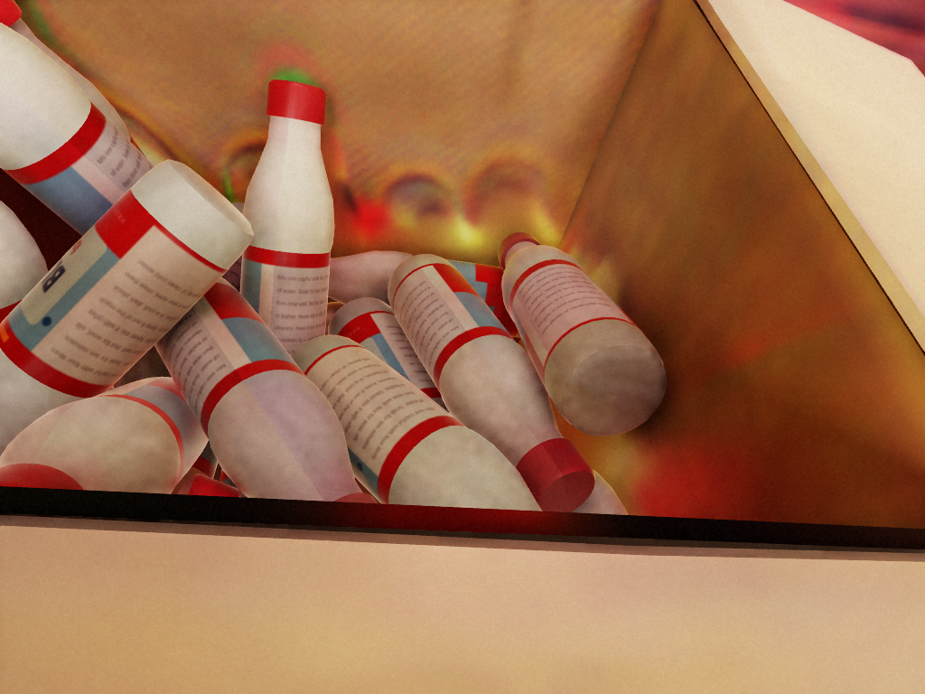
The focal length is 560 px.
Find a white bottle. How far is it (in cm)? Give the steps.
Location: (544, 290)
Edge pixels: (534, 366), (617, 304)
Span in the image = √((617 − 534)² + (366 − 304)²) = 104 px
Actual span ≈ 3.9 cm
Depth = focal length × actual span ÷ span in the image = 560 × 3.9 ÷ 104 = 21.0 cm
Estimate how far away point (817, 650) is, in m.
0.071
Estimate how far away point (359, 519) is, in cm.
6.6
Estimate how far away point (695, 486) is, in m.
0.170
